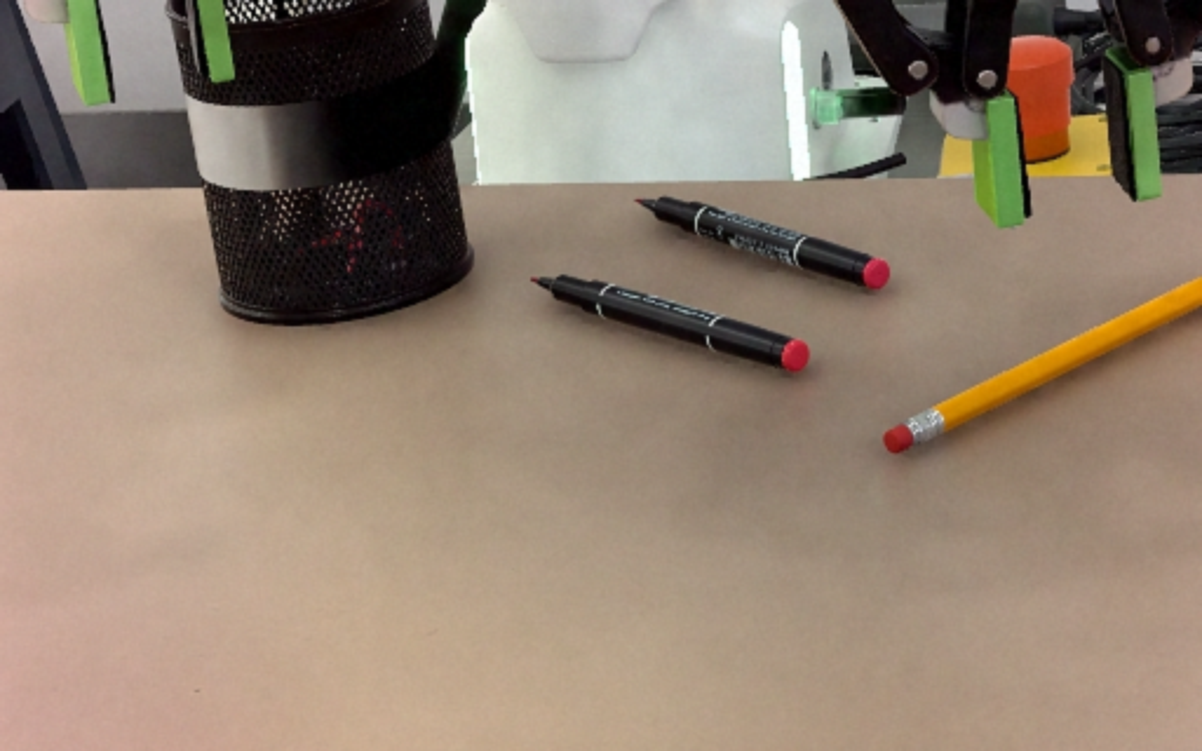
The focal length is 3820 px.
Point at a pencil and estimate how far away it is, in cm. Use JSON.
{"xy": [1088, 346], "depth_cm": 105.8}
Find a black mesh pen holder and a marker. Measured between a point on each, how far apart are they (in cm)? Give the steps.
Black mesh pen holder: at (318, 137), depth ≈ 116.1 cm
Marker: at (625, 306), depth ≈ 113.4 cm
Difference across the image ≈ 10.7 cm
Depth difference = 116.1 - 113.4 = 2.7 cm
Straight-line distance = √(difference across the image² + depth difference²) = √(10.7² + 2.7²) = 11.0 cm
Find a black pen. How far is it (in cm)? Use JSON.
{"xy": [764, 240], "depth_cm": 117.3}
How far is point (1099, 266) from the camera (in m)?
1.13
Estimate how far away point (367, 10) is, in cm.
115.5
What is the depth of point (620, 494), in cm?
102.1
